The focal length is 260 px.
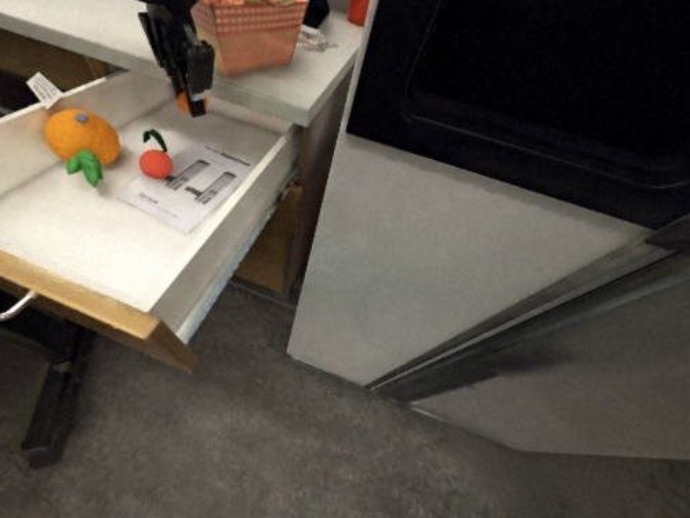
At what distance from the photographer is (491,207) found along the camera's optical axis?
0.259m

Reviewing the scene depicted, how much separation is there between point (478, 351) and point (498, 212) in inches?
11.04

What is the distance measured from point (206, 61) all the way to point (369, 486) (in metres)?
1.131

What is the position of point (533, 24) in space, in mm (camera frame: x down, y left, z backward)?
(-164, -125, -175)

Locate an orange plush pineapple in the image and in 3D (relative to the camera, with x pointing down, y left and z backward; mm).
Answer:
(72, 140), at (-196, 446, -338)

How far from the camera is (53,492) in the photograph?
0.676m

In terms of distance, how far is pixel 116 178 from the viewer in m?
0.399

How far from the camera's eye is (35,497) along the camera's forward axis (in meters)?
0.662

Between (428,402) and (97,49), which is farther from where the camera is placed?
(428,402)

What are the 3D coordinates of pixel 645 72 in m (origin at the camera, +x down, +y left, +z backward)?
(-0.131, -0.199, -0.189)

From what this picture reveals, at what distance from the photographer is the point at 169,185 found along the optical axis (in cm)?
41.6

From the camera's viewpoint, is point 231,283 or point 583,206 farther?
point 231,283

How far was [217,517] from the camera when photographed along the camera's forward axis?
2.492ft

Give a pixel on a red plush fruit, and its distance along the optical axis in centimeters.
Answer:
(151, 166), 38.4 centimeters

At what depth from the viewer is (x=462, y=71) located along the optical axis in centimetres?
20.3

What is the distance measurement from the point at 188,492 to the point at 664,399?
105.2cm

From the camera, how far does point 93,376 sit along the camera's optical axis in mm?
807

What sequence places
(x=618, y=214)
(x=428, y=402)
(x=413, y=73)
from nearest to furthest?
1. (x=413, y=73)
2. (x=618, y=214)
3. (x=428, y=402)

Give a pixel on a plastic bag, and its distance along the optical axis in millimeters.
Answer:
(316,42), 464 millimeters

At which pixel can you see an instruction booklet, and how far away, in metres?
(174, 196), 0.408 metres

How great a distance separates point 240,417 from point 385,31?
1.049 m
